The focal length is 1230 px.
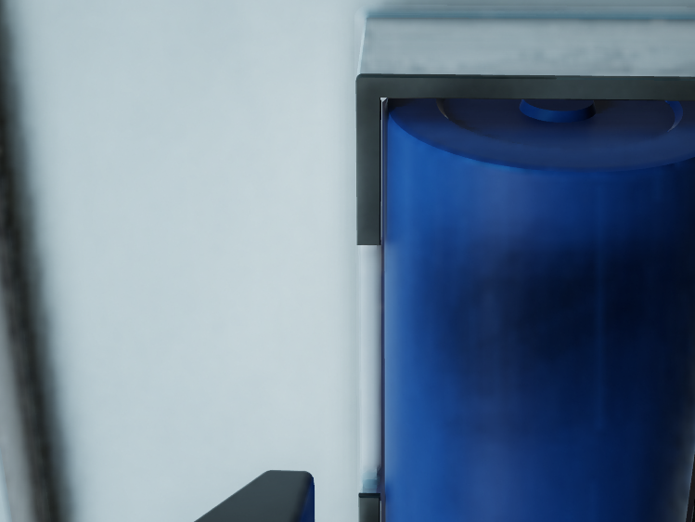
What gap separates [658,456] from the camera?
0.120m

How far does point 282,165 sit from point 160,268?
2.0 centimetres

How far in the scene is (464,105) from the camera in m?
0.119

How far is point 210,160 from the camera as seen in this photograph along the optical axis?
0.460ft

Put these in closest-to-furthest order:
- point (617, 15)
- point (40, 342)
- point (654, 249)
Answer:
point (654, 249) < point (617, 15) < point (40, 342)

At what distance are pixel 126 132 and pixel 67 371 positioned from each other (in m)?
0.033

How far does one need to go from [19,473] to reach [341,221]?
0.053 metres

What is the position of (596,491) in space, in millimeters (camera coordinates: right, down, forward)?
(24, 22, 118)

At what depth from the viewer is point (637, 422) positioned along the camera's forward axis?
0.380ft

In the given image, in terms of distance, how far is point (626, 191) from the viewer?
104mm

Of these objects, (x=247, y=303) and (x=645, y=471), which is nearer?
(x=645, y=471)

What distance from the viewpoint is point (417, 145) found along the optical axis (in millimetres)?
110

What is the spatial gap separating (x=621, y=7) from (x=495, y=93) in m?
0.025

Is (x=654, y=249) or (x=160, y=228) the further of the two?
(x=160, y=228)

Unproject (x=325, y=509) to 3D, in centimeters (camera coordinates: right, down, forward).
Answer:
(-0.3, 3.2, 16.2)

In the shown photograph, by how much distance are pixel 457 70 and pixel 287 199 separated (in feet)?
0.112

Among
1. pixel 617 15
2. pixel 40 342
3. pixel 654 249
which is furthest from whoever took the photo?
pixel 40 342

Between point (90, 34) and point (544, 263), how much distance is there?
5.8 cm

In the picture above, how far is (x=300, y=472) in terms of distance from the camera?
0.341 ft

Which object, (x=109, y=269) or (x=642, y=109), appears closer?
(x=642, y=109)

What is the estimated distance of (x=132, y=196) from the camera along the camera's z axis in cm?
14.3

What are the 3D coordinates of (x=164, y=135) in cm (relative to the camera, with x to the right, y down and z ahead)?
(-2.1, -1.4, 13.9)

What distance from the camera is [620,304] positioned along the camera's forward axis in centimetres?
10.9
